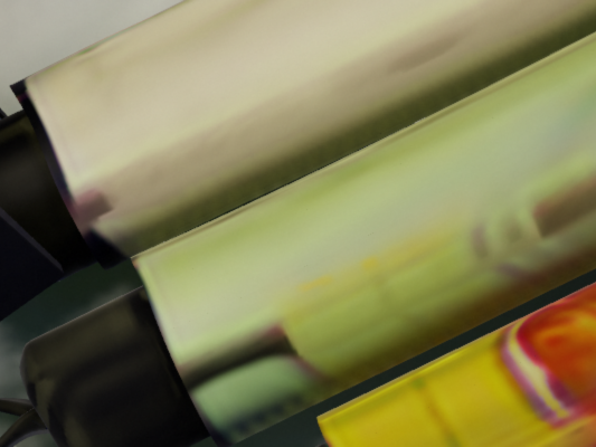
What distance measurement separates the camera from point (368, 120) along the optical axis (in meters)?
0.399

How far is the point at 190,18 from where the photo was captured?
404 millimetres

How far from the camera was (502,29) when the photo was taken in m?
0.397

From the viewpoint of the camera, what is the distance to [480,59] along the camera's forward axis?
400 mm

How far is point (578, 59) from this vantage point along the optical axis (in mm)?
384

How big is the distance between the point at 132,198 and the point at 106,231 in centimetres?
1.1

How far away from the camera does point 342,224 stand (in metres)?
0.372

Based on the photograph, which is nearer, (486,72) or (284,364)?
(284,364)

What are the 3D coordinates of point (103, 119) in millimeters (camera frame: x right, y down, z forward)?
(-46, -25, 392)

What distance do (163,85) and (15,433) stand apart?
91 mm

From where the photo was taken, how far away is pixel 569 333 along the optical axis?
358 millimetres

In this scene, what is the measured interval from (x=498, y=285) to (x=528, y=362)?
2.5cm

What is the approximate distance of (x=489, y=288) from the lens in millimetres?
375

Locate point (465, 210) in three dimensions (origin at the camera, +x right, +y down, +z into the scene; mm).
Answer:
(38, -3, 369)

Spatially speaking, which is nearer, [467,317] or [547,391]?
[547,391]

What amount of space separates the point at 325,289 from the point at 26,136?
9.0cm

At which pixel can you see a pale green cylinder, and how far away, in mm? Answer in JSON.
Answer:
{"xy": [259, 345], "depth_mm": 367}
